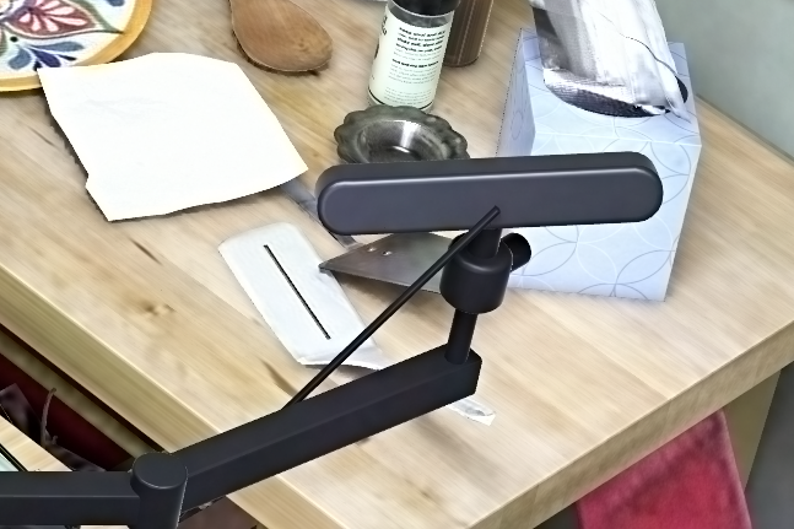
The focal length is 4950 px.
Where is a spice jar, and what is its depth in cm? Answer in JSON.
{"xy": [415, 39], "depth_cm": 336.6}
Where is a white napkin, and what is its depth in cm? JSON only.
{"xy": [118, 128], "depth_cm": 332.6}
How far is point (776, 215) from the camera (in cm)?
338.5
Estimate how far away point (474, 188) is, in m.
2.488
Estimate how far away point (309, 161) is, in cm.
335.6
